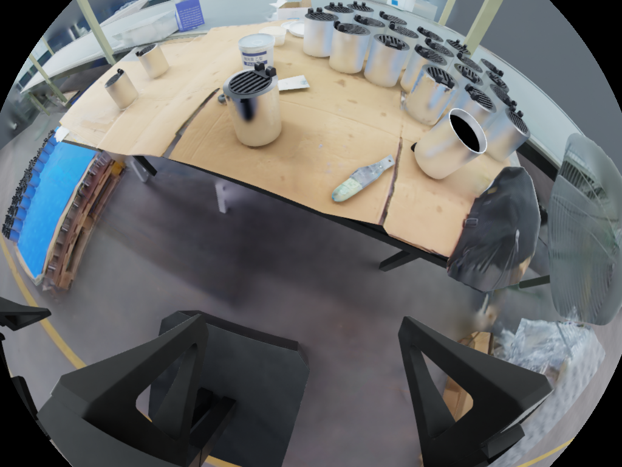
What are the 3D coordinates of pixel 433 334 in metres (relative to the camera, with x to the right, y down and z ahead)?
(0.050, 0.041, 0.079)

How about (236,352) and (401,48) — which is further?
(236,352)

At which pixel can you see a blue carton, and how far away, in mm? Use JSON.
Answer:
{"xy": [187, 10], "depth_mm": 590}

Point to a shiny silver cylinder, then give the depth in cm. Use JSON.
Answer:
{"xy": [254, 112], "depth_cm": 29.4}

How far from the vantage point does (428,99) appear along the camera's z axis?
1.162 ft

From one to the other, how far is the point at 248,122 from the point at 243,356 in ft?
2.446

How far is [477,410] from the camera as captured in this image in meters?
0.043

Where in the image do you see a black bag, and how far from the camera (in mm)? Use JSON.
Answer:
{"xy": [493, 225], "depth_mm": 289}

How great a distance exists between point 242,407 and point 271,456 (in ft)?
0.852

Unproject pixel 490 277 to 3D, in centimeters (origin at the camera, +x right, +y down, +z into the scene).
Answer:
(28.9, 7.1, 28.6)

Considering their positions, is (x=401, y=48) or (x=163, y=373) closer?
(x=401, y=48)

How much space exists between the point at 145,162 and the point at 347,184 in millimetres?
1308

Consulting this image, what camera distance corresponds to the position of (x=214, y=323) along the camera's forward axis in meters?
0.789

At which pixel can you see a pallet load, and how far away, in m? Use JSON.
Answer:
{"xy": [77, 162], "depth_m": 0.922}

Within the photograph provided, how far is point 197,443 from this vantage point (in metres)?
0.344

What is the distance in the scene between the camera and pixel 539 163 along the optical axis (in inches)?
22.84

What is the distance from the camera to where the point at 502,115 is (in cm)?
32.9

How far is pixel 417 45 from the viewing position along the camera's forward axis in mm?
345

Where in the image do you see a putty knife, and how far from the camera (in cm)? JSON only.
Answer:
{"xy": [285, 83], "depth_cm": 41.6}

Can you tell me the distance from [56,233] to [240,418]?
4.805ft

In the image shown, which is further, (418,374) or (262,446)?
(262,446)

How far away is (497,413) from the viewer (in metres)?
0.035
